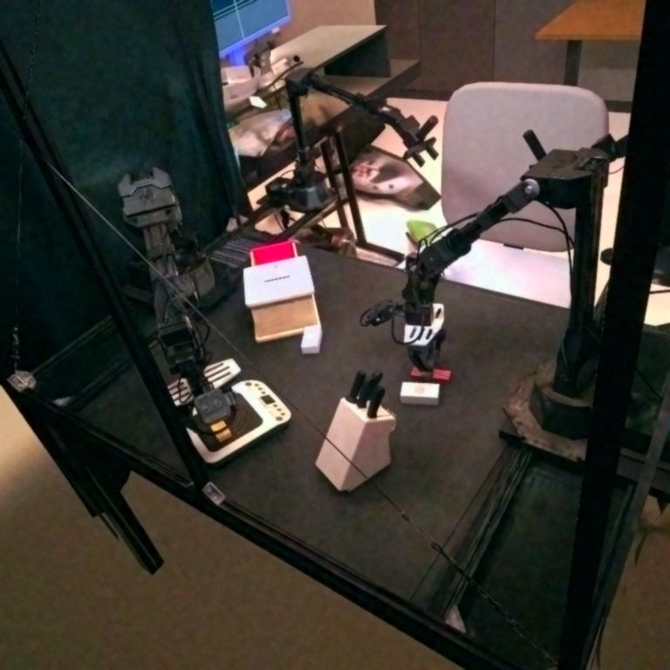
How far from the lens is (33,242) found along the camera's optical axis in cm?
125.2

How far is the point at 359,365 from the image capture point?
1.210 meters

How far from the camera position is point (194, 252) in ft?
4.583

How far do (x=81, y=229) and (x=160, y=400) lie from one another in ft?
0.915

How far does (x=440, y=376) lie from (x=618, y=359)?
768 mm

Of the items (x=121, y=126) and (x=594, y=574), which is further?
(x=121, y=126)

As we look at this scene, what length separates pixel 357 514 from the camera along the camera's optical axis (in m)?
0.938

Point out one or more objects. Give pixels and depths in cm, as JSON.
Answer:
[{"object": "wooden box", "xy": [290, 304], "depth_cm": 127.2}]

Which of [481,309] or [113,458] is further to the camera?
[481,309]

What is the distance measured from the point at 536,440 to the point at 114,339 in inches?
38.93

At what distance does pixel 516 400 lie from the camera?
1026mm

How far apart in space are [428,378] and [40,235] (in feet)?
2.903

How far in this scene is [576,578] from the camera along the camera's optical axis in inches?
20.56

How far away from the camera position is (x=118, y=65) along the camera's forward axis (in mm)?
1313

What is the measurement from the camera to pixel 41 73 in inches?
46.61

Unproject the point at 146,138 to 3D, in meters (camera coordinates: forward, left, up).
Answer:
(1.439, 0.467, 0.486)

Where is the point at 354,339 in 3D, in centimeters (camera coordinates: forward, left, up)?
(127.6, -4.3, -1.1)

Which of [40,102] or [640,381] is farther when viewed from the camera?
[40,102]
